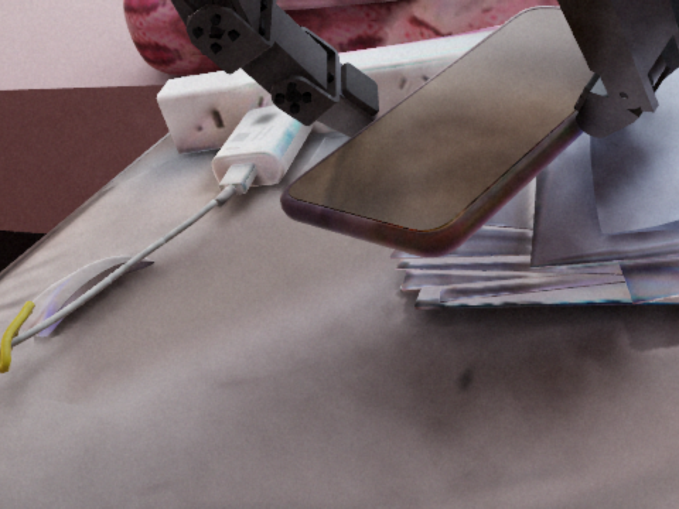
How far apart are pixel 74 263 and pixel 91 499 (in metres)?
0.185

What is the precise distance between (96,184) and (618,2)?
0.707m

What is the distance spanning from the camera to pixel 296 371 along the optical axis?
375 mm

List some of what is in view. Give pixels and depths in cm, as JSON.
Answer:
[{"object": "white phone charger", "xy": [246, 164], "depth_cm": 51.0}]

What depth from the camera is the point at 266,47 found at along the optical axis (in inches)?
13.05

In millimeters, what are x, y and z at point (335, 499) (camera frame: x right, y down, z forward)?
(-1, 82, 312)

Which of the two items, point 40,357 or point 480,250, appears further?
point 40,357

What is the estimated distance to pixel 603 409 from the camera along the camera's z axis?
1.025 feet

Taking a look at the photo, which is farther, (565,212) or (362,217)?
(565,212)

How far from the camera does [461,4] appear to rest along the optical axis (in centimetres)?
58.8

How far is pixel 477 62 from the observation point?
38.6 cm

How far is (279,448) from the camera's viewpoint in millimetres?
340

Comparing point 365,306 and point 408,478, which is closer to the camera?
point 408,478

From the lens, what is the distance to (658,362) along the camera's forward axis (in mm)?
324

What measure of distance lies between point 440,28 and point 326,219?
32.1cm

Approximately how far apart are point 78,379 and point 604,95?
251 millimetres

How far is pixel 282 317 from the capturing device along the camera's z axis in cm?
40.9

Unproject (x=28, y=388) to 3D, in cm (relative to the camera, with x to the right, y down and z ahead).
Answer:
(-13.6, 5.9, 41.6)
